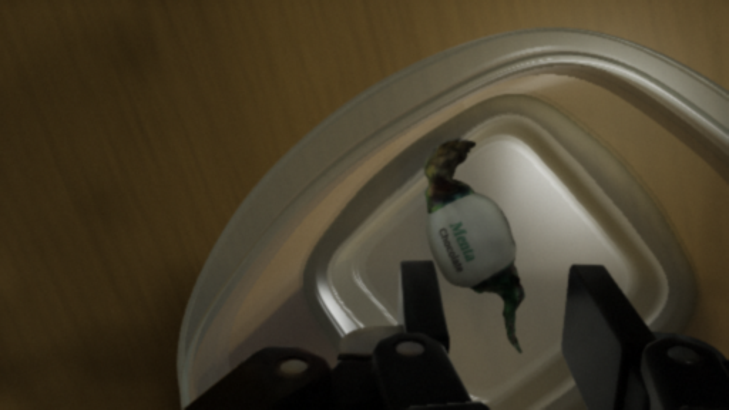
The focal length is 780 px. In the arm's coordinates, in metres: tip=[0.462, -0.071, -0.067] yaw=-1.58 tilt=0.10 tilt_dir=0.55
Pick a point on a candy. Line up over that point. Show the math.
Candy: pixel (471, 254)
Going straight down, the gripper lands at: (486, 270)
Offset right in the image ≈ -0.004 m
Offset up in the image ≈ 0.004 m
Image right, in the arm's axes = (cos(yaw), sin(yaw)) = (cos(-1.58), sin(-1.58)) = (-0.009, -1.000)
Image up, in the arm's axes = (-sin(yaw), cos(yaw)) = (1.000, -0.009)
Move = offset right · image right + offset up · image up = -0.004 · (-0.009, -1.000) + 0.004 · (1.000, -0.009) = (0.004, 0.004) m
New position = tip + move = (0.462, -0.071) + (0.004, 0.004) = (0.466, -0.067) m
Distance to move = √(0.004² + 0.004²) = 0.006 m
Lined up before moving (within 0.02 m)? 0.006 < 0.02, so yes
